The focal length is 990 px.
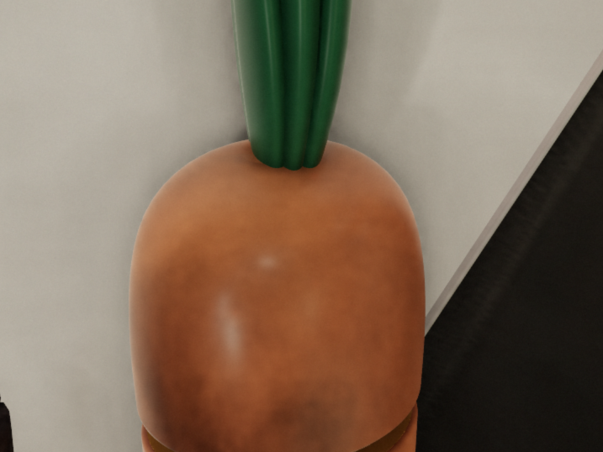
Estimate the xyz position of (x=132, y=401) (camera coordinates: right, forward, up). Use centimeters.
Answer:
(-2.8, 16.3, -2.9)

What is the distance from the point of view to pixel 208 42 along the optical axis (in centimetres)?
13.9

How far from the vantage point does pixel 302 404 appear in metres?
0.119

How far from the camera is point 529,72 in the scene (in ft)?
0.469

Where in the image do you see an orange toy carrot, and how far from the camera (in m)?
(230, 362), 0.117 m

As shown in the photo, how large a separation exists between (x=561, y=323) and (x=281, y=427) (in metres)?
0.065

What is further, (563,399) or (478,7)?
(563,399)

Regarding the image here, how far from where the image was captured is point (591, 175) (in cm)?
15.5

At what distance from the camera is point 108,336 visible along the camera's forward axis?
6.20 inches

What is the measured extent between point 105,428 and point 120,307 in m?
0.023

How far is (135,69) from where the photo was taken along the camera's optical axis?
14.0 cm

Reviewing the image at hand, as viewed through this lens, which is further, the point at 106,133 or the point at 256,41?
the point at 106,133

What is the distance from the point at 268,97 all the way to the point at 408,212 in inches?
0.99

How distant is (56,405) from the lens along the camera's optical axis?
162 millimetres

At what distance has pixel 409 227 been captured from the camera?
0.127 meters

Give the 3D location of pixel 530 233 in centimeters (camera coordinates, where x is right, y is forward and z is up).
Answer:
(3.6, 15.9, -0.1)

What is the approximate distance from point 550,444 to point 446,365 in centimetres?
2.5
